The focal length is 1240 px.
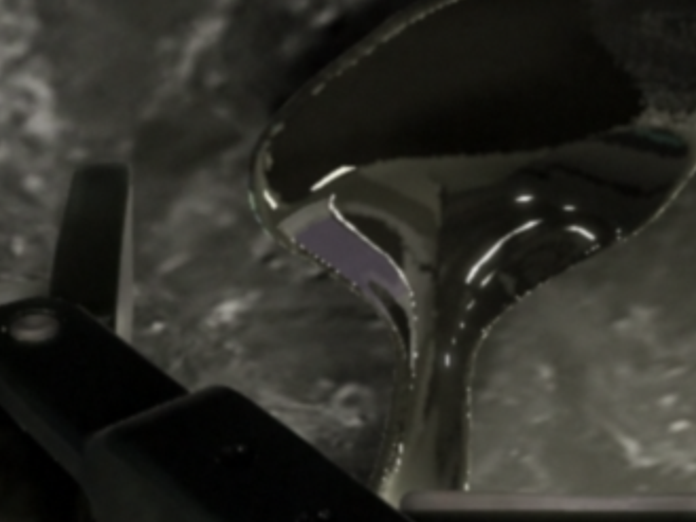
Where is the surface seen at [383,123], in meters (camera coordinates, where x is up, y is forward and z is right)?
(0.018, 0.163, 0.005)

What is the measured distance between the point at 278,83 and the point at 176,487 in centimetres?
8.9

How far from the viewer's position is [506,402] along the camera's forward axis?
22.9 centimetres

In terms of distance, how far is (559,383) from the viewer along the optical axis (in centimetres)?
22.6

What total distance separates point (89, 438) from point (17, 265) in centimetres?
10.0

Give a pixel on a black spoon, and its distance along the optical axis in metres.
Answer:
(493, 161), 0.177 metres

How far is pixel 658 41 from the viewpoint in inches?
5.40

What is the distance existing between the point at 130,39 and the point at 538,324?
90 millimetres

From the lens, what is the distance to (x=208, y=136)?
0.17m

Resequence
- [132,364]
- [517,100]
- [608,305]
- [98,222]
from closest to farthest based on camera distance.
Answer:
1. [132,364]
2. [98,222]
3. [517,100]
4. [608,305]

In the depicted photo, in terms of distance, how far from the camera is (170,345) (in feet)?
0.69

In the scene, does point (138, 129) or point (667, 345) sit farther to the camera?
point (667, 345)

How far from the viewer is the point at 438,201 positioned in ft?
0.59

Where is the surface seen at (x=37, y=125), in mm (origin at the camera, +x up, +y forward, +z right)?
(19, 168, -43)

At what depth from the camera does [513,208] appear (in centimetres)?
18.1

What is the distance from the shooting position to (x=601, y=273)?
0.20 m

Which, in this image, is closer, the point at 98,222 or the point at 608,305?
the point at 98,222
